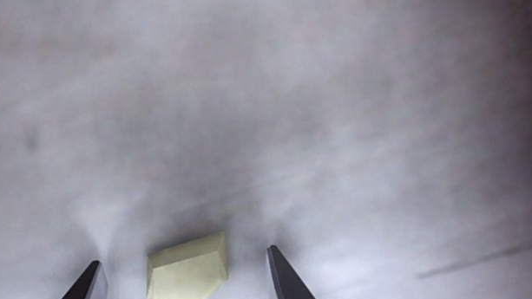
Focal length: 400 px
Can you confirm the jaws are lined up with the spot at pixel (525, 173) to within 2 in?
No.

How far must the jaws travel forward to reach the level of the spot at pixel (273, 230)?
About 0.3 in.

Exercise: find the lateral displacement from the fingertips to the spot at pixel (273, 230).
Right: 0.9 in.

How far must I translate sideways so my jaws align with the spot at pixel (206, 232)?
Right: 0.2 in.

